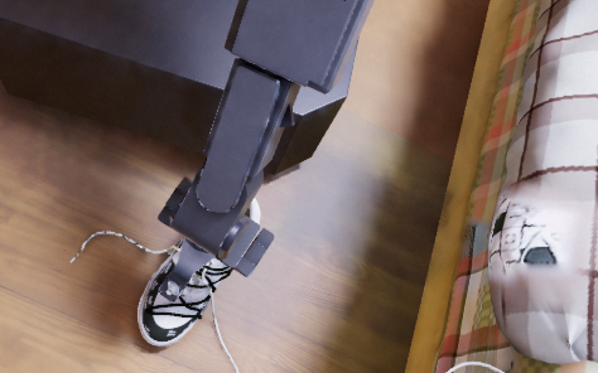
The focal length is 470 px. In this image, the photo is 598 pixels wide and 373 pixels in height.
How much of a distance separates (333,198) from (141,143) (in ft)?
1.254

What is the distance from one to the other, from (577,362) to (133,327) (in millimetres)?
615

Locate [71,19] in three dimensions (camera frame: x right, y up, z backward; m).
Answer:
(-0.320, 0.235, -0.662)

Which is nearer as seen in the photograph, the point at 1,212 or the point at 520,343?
the point at 520,343

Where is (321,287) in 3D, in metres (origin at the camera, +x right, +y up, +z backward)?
(0.040, -0.185, -0.854)

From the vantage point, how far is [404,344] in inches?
33.44

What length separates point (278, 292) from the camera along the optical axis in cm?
83.0

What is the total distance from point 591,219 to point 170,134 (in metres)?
0.637

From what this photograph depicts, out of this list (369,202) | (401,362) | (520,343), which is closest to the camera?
(520,343)

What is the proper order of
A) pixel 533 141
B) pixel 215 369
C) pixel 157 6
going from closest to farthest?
pixel 533 141 < pixel 157 6 < pixel 215 369

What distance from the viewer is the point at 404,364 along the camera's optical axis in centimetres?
83.4

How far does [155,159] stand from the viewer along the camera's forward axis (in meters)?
0.875

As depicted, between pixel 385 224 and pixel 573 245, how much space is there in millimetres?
504

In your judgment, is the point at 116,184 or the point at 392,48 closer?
the point at 116,184

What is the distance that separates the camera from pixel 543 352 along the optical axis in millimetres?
460

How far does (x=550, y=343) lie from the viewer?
0.448 metres

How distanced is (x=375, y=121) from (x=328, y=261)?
1.130ft

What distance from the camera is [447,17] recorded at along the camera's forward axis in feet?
4.049

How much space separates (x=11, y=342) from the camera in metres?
0.701

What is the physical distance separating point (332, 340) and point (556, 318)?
0.449 m

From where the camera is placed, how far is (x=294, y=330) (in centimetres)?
81.1

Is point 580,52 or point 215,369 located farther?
point 215,369

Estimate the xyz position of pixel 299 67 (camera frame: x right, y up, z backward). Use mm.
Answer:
(1, 101, -401)
